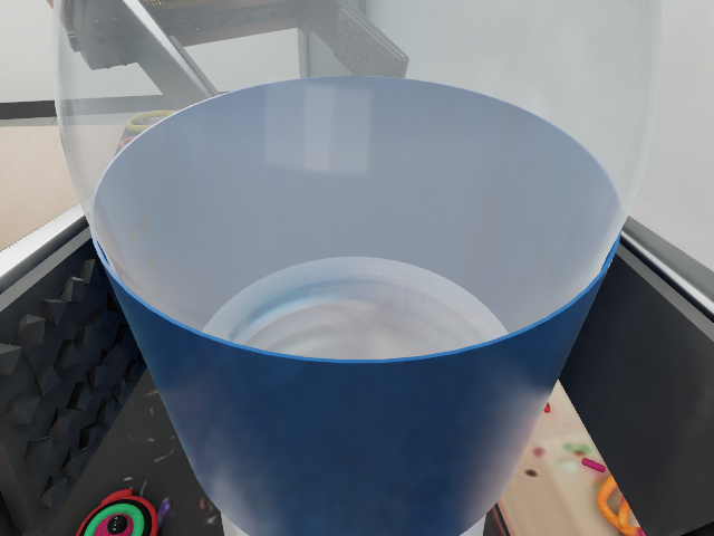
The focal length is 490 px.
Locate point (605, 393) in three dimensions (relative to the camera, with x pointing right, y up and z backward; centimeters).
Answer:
(3.1, -1.6, -6.2)

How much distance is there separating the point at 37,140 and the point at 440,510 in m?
0.726

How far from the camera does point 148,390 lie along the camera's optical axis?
1.106 ft

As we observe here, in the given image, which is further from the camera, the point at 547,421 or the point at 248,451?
the point at 547,421

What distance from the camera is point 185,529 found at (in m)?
0.269

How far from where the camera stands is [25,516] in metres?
0.049

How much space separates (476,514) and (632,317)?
36 mm

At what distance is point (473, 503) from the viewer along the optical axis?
0.065 metres

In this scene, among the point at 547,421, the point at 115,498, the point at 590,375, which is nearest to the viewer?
the point at 590,375

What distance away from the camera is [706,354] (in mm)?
44

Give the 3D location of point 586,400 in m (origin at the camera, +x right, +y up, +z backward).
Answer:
(0.031, -0.018, -0.067)

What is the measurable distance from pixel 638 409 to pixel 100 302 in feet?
0.212

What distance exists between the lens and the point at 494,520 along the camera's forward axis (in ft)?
0.904

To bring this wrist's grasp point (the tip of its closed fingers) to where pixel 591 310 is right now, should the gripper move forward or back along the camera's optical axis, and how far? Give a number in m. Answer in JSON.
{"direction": "back", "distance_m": 0.024}

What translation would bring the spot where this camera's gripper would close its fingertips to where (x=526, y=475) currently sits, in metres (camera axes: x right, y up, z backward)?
(0.104, -0.131, -0.210)

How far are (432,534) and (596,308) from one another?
37mm

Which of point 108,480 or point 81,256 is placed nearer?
point 81,256

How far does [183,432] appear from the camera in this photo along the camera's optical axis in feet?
0.203

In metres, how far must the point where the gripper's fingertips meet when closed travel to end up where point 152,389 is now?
0.298

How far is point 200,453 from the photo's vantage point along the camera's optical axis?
0.202 feet

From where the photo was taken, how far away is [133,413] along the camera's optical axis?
1.059 ft

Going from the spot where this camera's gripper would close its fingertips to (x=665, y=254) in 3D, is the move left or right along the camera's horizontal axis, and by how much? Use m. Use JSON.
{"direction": "right", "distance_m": 0.036}

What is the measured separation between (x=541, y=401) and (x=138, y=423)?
1.042 ft

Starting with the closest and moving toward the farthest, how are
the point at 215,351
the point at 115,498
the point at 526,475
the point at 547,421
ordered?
the point at 215,351 → the point at 115,498 → the point at 526,475 → the point at 547,421

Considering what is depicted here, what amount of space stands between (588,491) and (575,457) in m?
0.022

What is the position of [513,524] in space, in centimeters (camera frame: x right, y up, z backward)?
(8.9, -14.5, -27.8)
